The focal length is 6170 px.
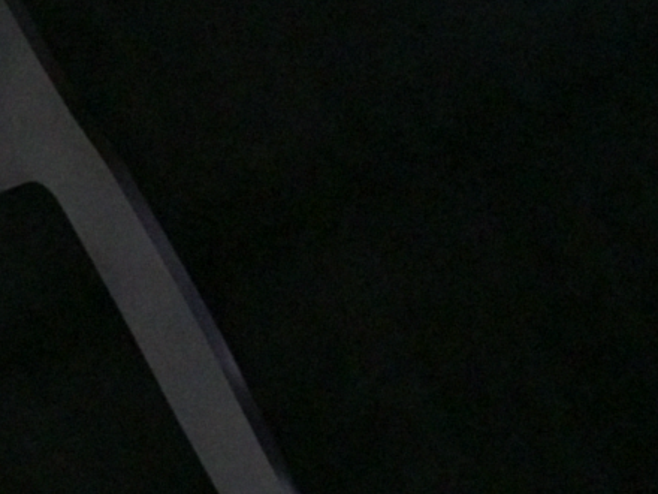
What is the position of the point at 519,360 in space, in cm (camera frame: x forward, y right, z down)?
(60.3, 1.9, 1.1)

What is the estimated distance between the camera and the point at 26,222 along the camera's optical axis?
0.641 metres

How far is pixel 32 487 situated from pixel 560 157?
8.9 cm

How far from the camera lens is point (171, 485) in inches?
25.19

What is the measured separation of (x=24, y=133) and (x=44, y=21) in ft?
0.235

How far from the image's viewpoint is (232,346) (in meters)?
0.628

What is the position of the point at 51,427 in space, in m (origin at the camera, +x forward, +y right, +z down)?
(0.649, -0.029, 0.019)

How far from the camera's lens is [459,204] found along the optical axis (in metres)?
0.602

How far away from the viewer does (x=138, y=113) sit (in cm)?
62.6

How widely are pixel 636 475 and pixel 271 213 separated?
0.048 m

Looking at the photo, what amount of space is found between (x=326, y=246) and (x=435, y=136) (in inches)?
0.81

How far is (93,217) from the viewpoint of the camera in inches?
22.00

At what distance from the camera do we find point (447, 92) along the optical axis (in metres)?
0.598

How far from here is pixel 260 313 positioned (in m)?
0.624

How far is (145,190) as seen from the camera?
2.062ft

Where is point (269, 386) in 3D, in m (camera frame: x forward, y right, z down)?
(0.626, -0.006, 0.014)
